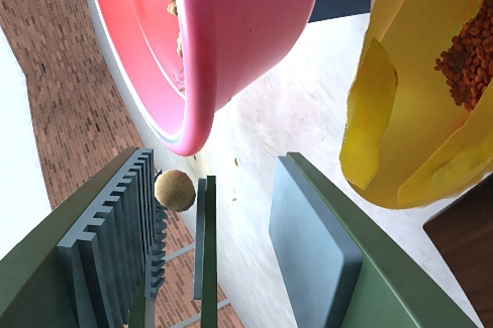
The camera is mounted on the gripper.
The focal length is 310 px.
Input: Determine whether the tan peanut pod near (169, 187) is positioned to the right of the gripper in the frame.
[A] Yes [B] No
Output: B
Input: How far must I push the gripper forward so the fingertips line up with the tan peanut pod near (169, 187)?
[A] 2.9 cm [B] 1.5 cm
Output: B
